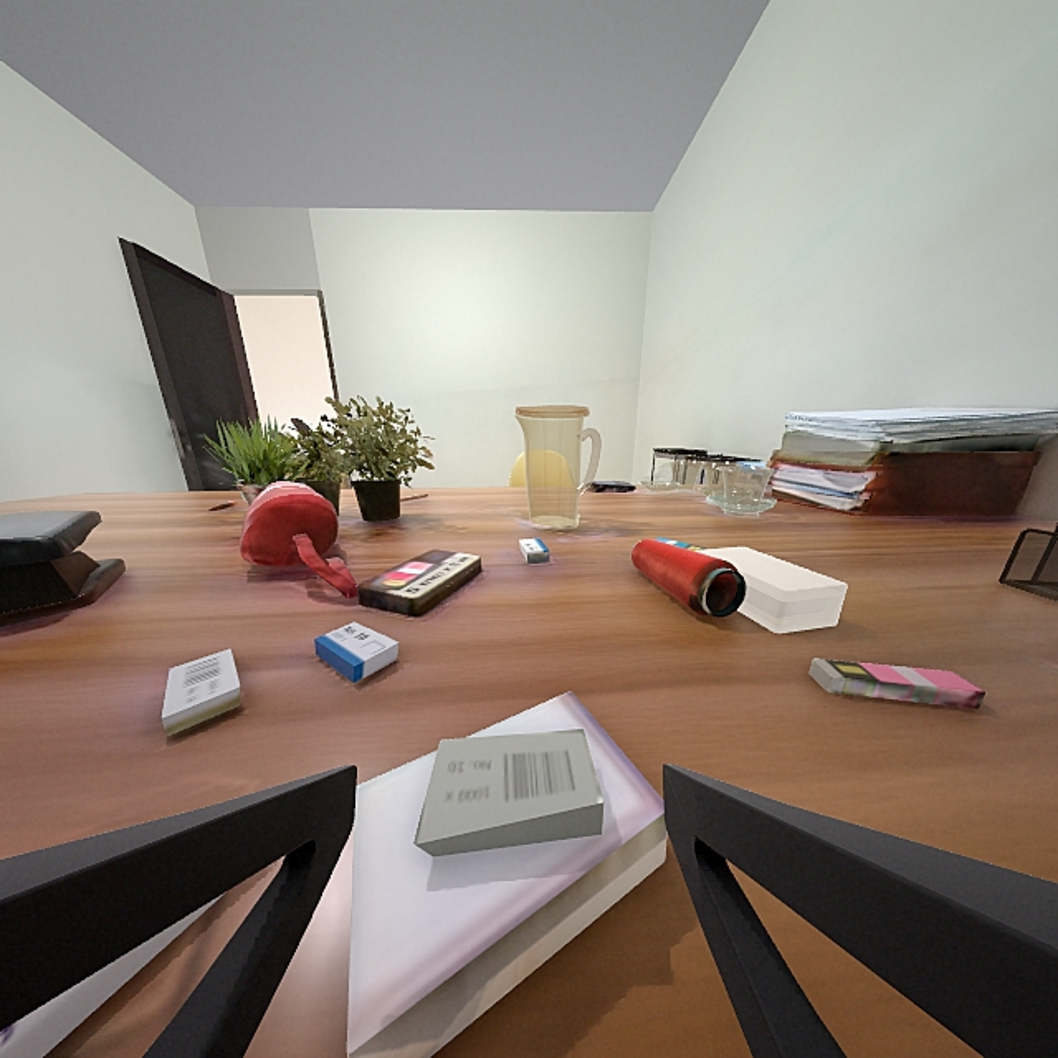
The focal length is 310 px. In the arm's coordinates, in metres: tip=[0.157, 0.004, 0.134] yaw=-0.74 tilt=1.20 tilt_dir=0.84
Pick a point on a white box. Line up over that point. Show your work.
White box: at (767, 595)
Where the gripper would land: (512, 891)
Gap right in the picture ~ 0.192 m
Gap up in the picture ~ 0.168 m
Picture right, in the arm's axes = (cos(yaw), sin(yaw)) = (cos(-0.74), sin(-0.74)) = (0.738, -0.674)
Picture up, in the arm's axes = (-sin(yaw), cos(yaw)) = (0.674, 0.738)
Move = gap right * picture right + gap up * picture up = 0.192 * (0.738, -0.674) + 0.168 * (0.674, 0.738) = (0.255, -0.005) m
Target = tip + move = (0.157, 0.004) + (0.255, -0.005) = (0.412, -0.001) m
Distance to move = sqrt(0.255**2 + (-0.005)**2) = 0.255 m
Lined up already (within 0.02 m)? 0.255 >= 0.02, so no
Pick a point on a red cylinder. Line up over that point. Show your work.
Red cylinder: at (698, 590)
Where the gripper would land: (512, 891)
Gap right in the picture ~ 0.143 m
Gap up in the picture ~ 0.178 m
Picture right, in the arm's axes = (cos(yaw), sin(yaw)) = (cos(-0.74), sin(-0.74)) = (0.738, -0.674)
Picture up, in the arm's axes = (-sin(yaw), cos(yaw)) = (0.674, 0.738)
Move = gap right * picture right + gap up * picture up = 0.143 * (0.738, -0.674) + 0.178 * (0.674, 0.738) = (0.226, 0.035) m
Target = tip + move = (0.157, 0.004) + (0.226, 0.035) = (0.383, 0.039) m
Distance to move = sqrt(0.226**2 + 0.035**2) = 0.229 m
Lined up already (within 0.02 m)? 0.229 >= 0.02, so no
